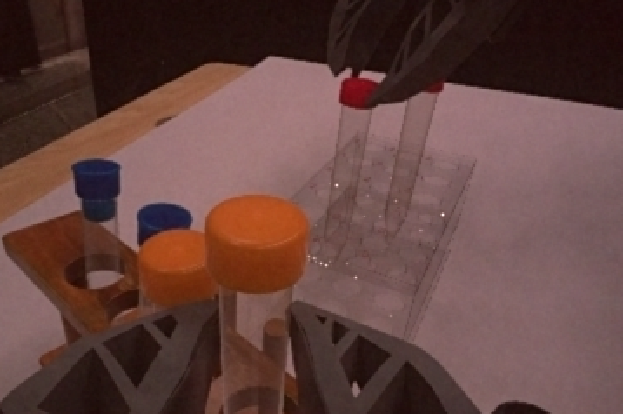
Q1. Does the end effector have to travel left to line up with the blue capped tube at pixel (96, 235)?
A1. yes

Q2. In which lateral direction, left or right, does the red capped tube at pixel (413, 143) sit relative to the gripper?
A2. right

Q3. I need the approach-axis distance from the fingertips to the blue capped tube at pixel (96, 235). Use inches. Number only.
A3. 2.5

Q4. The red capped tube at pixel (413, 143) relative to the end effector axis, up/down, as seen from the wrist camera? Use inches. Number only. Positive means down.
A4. -0.4

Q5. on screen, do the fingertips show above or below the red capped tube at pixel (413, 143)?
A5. below

